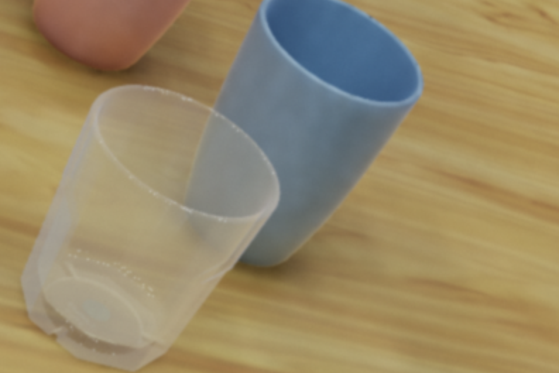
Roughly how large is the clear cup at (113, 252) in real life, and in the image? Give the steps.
True size ~ 11.3 cm
Opposite edges: (54, 333), (216, 111)
Apparent size = sqrt((216 - 54)**2 + (333 - 111)**2) = 275 px
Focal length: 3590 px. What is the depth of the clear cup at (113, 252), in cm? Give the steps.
Depth = focal length * true size / apparent size = 3590 * 11.3 / 275 = 147.5 cm
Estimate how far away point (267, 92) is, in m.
1.518
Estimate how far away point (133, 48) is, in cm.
163.2
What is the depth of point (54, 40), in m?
1.631
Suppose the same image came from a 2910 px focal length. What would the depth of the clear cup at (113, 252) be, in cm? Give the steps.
Depth = focal length * true size / apparent size = 2910 * 11.3 / 275 = 119.6 cm
